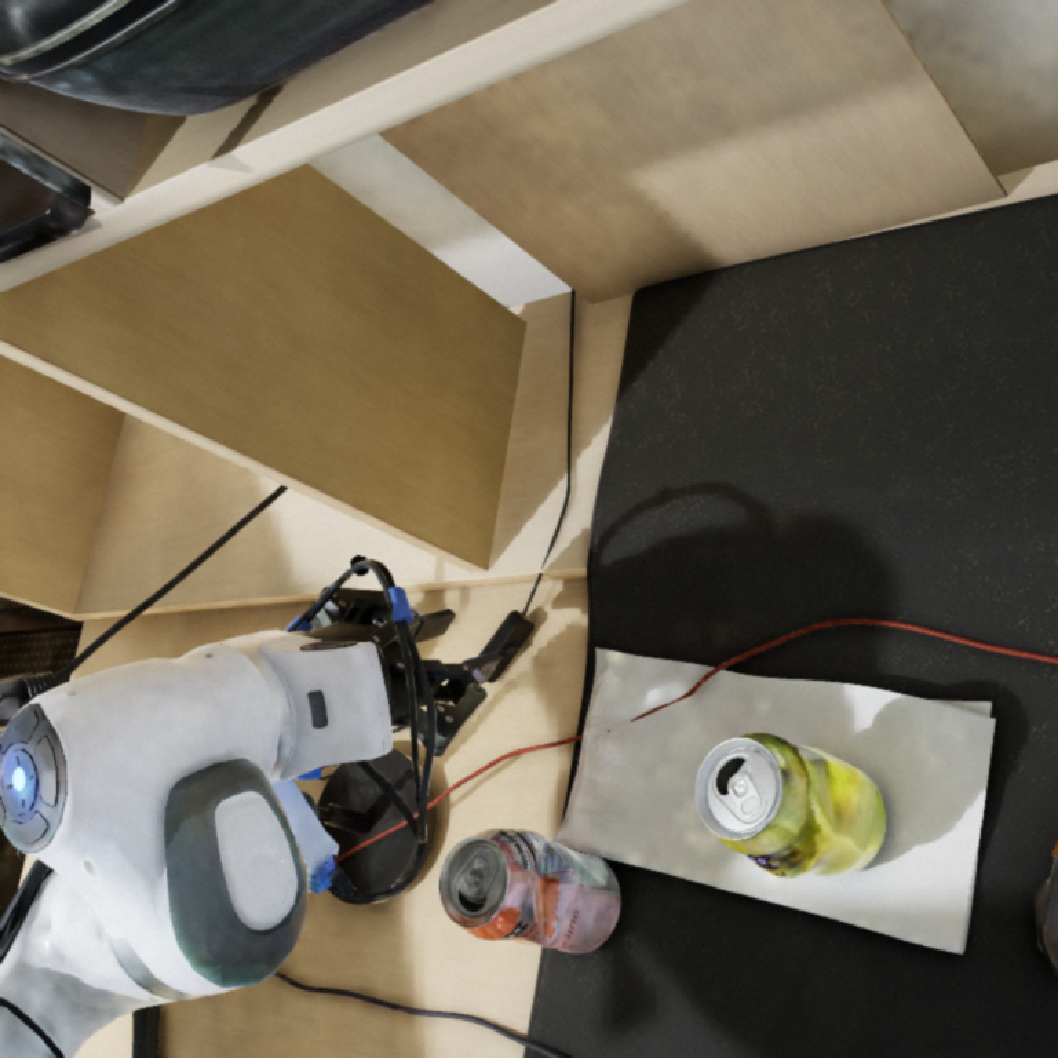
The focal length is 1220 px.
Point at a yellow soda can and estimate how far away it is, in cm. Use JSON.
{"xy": [813, 812], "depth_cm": 64.2}
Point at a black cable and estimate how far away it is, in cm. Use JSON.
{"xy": [203, 558], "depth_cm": 91.6}
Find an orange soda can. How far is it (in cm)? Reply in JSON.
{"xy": [492, 901], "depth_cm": 73.4}
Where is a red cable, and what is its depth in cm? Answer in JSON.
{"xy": [717, 670], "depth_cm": 80.1}
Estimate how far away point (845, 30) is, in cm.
67.0
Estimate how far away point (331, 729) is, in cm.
67.5
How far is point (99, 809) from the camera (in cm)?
58.3
